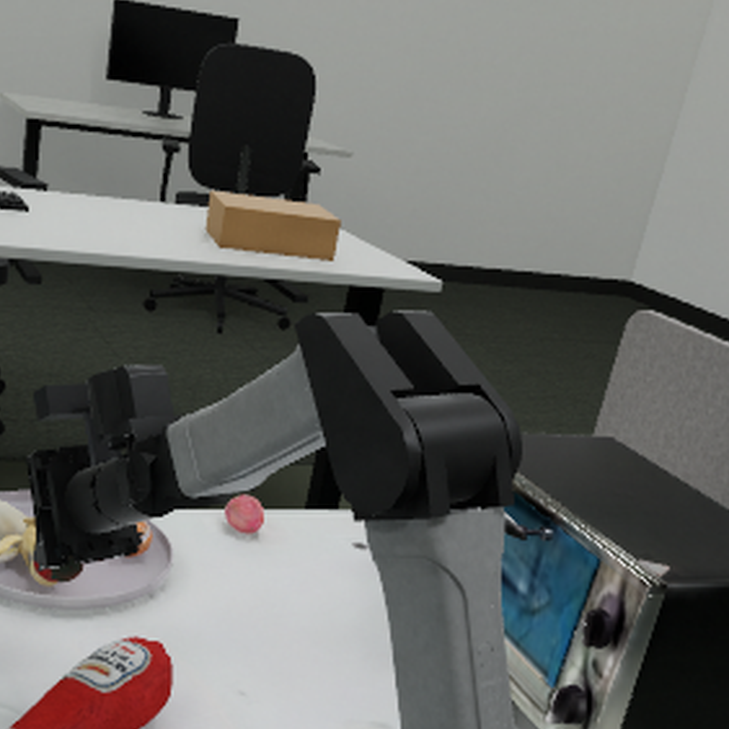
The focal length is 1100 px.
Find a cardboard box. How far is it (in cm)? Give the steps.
Location: (231, 231)
Edges: (206, 218), (338, 235)
Size in pixels = √((338 - 206)² + (235 - 218)²) = 133 px
Real size ≈ 29.9 cm
Distance from the camera = focal length × real size / size in pixels = 1100 × 29.9 / 133 = 247.3 cm
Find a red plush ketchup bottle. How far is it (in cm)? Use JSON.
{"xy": [107, 707], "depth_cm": 92.2}
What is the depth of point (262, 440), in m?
0.709
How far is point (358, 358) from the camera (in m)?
0.602
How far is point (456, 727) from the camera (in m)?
0.594
